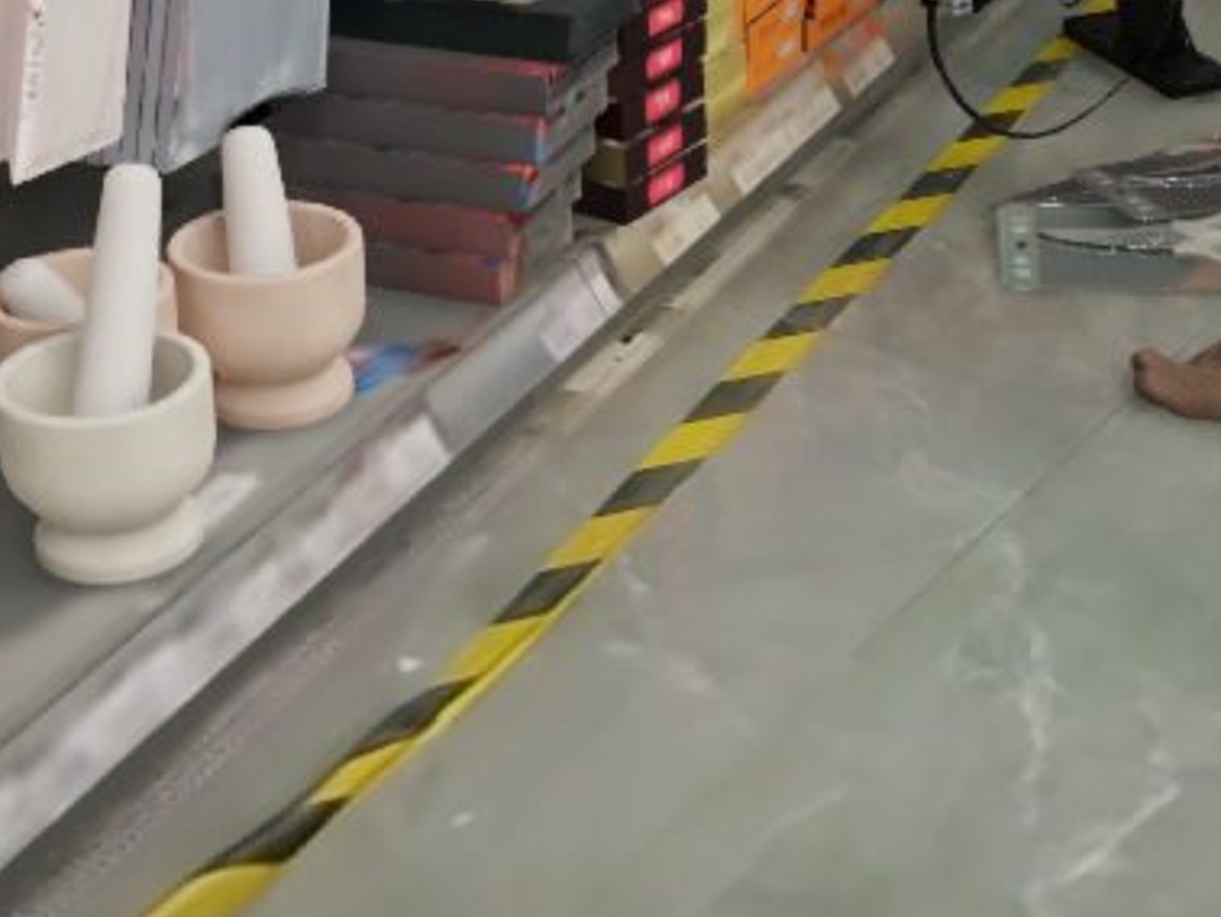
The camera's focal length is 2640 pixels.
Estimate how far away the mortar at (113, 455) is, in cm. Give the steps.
Physical size ≈ 11.1 cm
Opposite edges: (0, 464), (212, 448)
Size in pixels = √((212 − 0)² + (464 − 448)²) = 213 px
Distance from the camera = focal length × physical size / size in pixels = 2640 × 11.1 / 213 = 137.6 cm
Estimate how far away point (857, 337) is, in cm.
195.6
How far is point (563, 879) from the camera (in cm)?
138.8
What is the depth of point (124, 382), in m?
1.429
